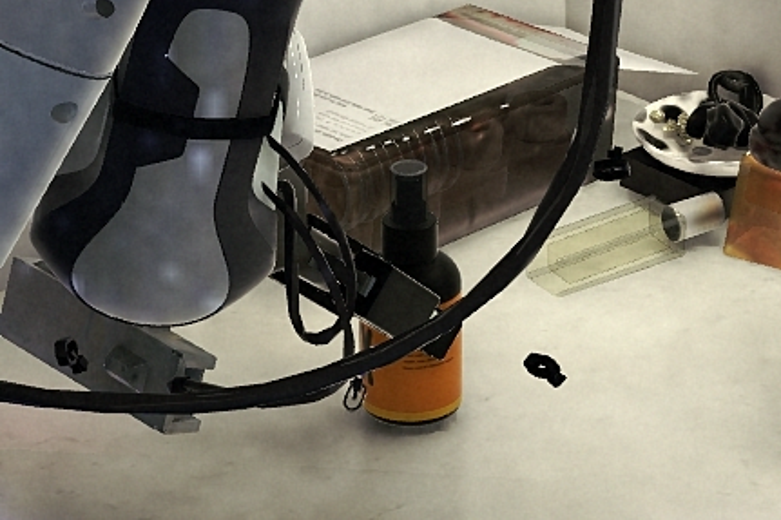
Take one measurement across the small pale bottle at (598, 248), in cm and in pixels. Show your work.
Physical span: about 8.8 cm
Edges: (527, 274), (684, 219)
Apparent span = sqrt((684 - 527)^2 + (274 - 219)^2) = 166 px
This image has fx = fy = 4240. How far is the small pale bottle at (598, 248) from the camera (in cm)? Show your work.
Depth = focal length * physical span / apparent span = 4240 * 8.8 / 166 = 224.8 cm
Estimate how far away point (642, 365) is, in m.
2.093
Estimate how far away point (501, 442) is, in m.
2.019
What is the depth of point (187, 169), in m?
1.667
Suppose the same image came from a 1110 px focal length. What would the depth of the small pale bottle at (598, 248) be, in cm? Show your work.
Depth = focal length * physical span / apparent span = 1110 * 8.8 / 166 = 58.8 cm
